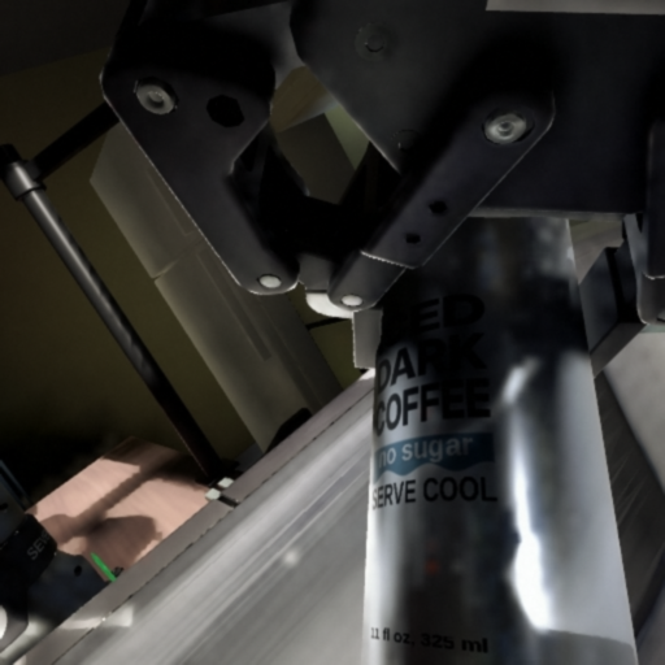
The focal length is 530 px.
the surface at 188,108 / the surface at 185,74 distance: 0.6 centimetres.
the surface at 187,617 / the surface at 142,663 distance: 1.7 centimetres.
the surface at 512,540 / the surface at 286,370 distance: 184.0 centimetres.
